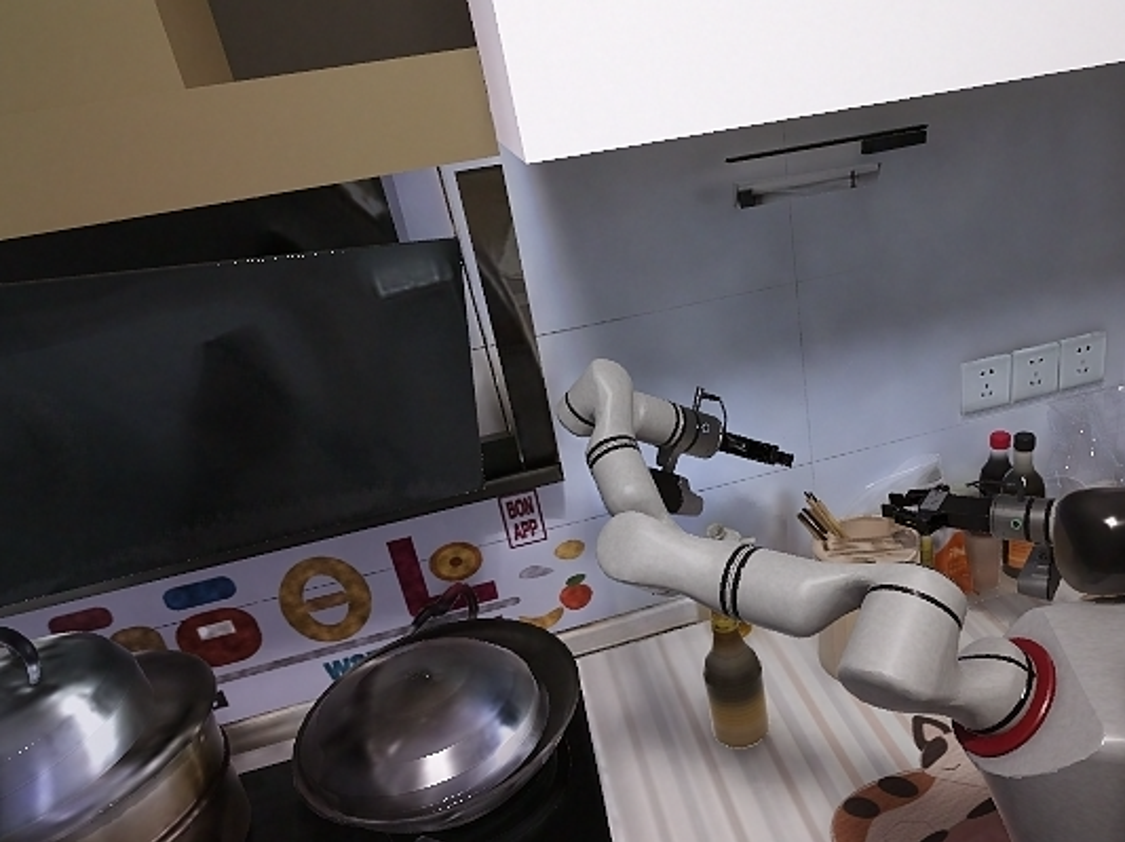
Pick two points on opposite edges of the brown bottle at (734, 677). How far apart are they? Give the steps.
Physical span ≈ 7.5 cm
Opposite edges: (705, 683), (761, 673)
Span in the image = √((761 − 705)² + (683 − 673)²) = 57 px
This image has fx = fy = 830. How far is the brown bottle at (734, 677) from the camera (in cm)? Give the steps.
Depth = focal length × physical span / span in the image = 830 × 7.5 / 57 = 109.2 cm
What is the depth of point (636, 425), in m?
0.96
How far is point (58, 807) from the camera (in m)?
0.86
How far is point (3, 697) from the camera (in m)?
0.89
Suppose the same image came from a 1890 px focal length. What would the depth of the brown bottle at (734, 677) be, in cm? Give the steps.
Depth = focal length × physical span / span in the image = 1890 × 7.5 / 57 = 248.7 cm
